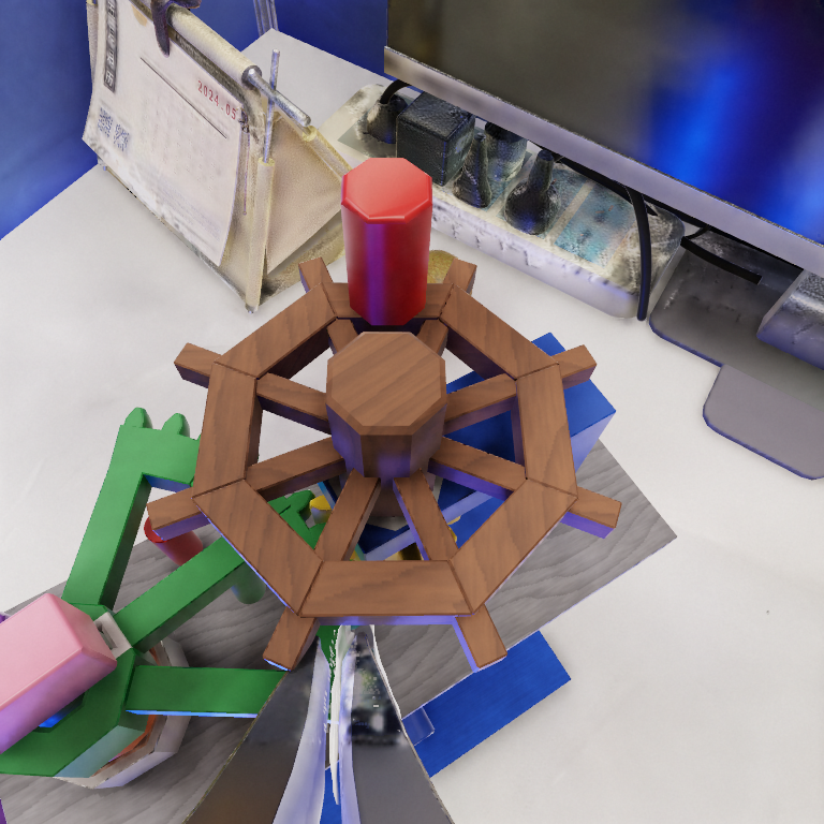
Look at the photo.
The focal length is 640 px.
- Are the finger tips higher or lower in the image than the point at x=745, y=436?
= lower
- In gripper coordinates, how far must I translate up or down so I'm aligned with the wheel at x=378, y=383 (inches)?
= 1.6 up
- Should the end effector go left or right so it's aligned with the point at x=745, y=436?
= right
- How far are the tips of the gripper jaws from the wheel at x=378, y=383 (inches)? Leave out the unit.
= 1.8
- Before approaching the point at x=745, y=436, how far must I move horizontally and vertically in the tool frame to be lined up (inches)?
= 9.2 right, 4.7 down
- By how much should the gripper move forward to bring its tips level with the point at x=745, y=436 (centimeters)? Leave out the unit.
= 27.8
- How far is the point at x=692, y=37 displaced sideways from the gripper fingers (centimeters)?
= 13.9 right
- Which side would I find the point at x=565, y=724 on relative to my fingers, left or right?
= right
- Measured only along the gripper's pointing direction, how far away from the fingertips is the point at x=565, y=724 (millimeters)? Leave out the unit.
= 146
